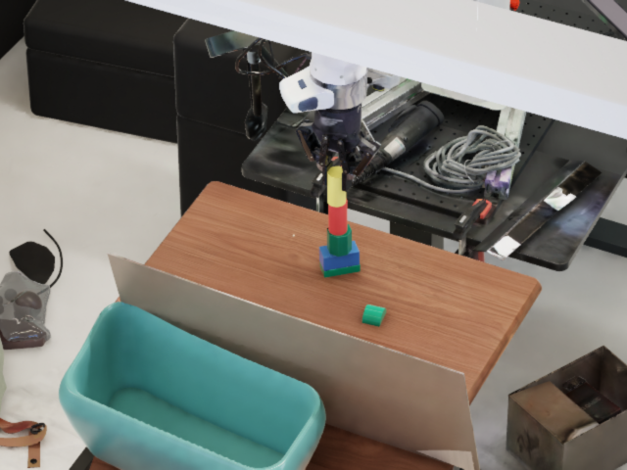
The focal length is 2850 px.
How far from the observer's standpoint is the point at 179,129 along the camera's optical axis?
5.454 metres

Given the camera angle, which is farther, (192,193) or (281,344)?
(192,193)

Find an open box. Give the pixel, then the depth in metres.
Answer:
[585, 446], 5.210 metres

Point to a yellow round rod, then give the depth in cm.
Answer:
[336, 181], 447.4 cm

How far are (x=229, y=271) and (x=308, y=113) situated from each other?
483 millimetres

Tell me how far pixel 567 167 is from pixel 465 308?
43.3 centimetres

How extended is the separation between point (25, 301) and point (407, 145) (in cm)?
106.5

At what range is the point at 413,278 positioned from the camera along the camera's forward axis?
4599 mm

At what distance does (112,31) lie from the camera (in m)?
5.926

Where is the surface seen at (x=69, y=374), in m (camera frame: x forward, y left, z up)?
(4.393, 0.376, -0.215)

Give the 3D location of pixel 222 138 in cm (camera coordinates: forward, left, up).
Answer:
(541.9, 17.2, 18.3)

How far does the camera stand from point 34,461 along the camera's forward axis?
17.484ft

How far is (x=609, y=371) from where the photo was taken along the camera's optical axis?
537.9 cm

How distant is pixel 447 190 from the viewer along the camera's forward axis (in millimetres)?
4793

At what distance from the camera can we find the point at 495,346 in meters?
4.477

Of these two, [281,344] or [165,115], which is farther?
[165,115]

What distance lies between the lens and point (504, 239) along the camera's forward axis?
4.708m

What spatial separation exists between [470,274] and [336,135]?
0.360m

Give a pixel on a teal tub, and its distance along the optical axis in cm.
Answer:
[137, 389], 460.6 cm

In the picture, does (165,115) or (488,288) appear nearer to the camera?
(488,288)

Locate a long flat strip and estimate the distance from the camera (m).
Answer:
[541,210], 4.766 m
